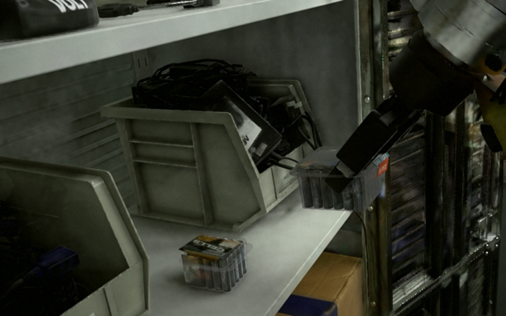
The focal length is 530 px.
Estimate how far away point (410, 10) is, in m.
0.797
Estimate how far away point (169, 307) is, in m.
0.596
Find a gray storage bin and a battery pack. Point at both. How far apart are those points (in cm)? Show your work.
Gray storage bin: pixel (162, 168), depth ≈ 80.6 cm
Battery pack: pixel (224, 255), depth ≈ 60.4 cm
Gap in the image plane ≈ 14.3 cm
Depth gap = 80.6 - 60.4 = 20.2 cm
Straight-line distance = √(gap in the image plane² + depth gap²) = √(14.3² + 20.2²) = 24.7 cm
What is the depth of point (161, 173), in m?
0.811
